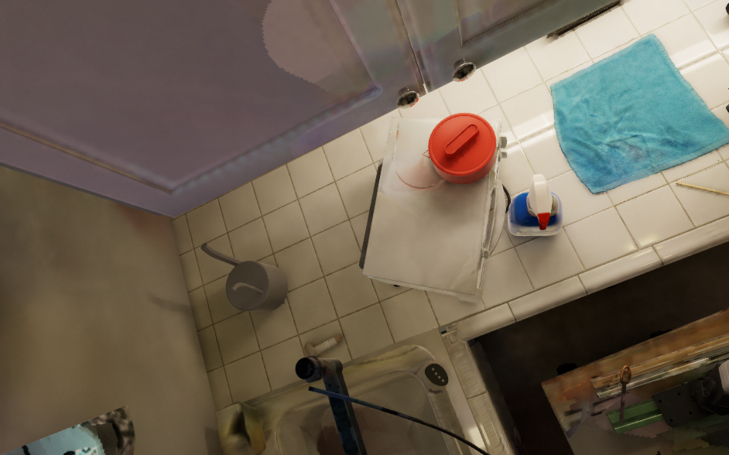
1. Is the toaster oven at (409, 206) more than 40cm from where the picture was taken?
yes
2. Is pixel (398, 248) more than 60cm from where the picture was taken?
yes
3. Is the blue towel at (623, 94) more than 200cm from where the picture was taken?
no
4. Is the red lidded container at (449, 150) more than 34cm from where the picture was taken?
yes
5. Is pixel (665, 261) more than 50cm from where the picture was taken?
yes
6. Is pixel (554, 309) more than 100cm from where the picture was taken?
yes
